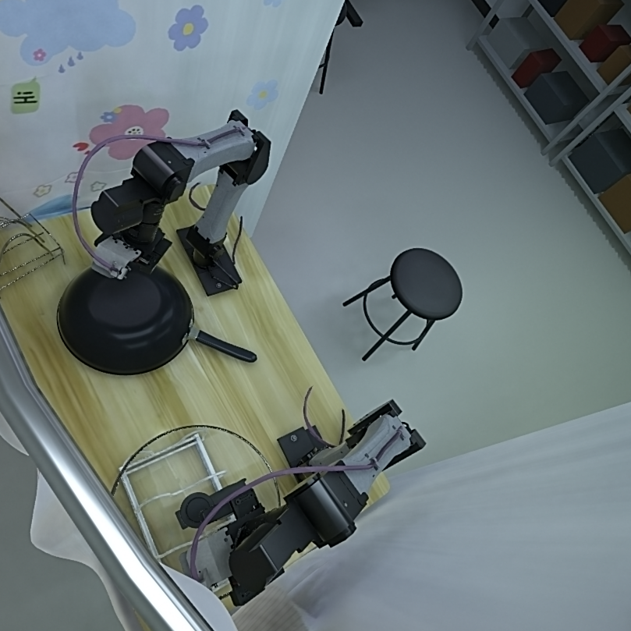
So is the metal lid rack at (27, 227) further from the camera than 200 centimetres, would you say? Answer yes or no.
no
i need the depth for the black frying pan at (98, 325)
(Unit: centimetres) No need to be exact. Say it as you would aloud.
one hundred eight centimetres
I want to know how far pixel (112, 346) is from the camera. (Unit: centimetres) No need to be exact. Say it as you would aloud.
one hundred nine centimetres
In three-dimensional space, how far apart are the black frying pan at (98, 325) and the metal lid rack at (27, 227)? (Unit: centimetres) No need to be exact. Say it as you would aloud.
twenty-seven centimetres
